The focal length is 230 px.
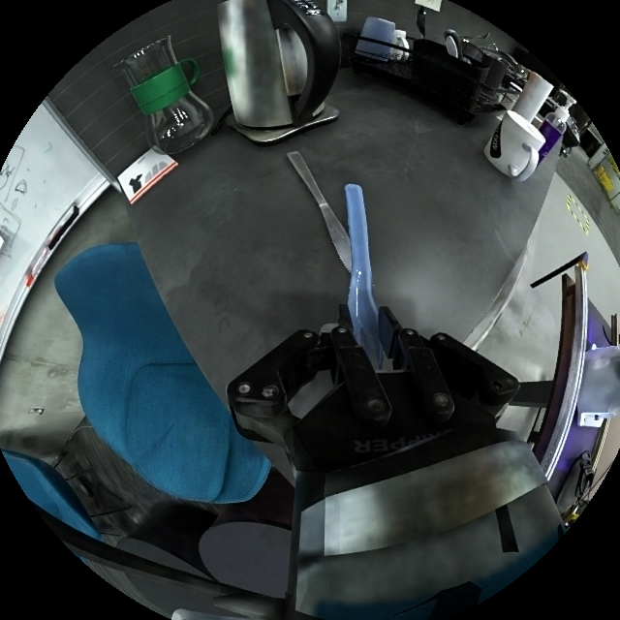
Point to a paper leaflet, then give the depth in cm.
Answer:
[142,166], 30.3 cm

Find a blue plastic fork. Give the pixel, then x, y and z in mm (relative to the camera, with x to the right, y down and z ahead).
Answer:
(361, 304), at (39, -4, 174)

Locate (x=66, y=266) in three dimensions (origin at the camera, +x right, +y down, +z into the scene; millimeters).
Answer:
(-603, -107, 345)

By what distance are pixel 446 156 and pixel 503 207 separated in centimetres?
12.2

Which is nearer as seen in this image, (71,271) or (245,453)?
(71,271)

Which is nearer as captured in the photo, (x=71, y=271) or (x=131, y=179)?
(x=131, y=179)

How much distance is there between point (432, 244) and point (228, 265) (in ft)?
0.74

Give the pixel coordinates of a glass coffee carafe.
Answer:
(179, 132)

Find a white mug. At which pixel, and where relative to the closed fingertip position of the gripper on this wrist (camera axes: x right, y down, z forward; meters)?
(514, 144), offset (0.299, -0.277, 0.038)

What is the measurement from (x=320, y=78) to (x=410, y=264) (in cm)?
23.3

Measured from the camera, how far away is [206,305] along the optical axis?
0.735 ft

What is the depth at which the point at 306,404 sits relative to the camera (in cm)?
19.5

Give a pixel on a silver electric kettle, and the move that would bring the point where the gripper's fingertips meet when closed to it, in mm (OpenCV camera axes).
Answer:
(268, 58), offset (-89, -315, -5)

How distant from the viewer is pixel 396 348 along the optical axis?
0.13m

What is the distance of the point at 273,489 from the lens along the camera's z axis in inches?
29.92

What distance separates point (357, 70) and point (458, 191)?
1.544ft

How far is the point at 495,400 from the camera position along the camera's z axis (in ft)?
0.24

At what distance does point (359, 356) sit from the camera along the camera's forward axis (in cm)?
9.5

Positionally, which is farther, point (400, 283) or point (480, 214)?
point (480, 214)

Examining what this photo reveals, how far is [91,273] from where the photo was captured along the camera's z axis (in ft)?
1.26

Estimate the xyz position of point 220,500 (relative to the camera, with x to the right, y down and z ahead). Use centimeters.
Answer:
(-29.3, 62.2, 54.6)

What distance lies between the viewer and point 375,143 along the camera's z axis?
0.28 m
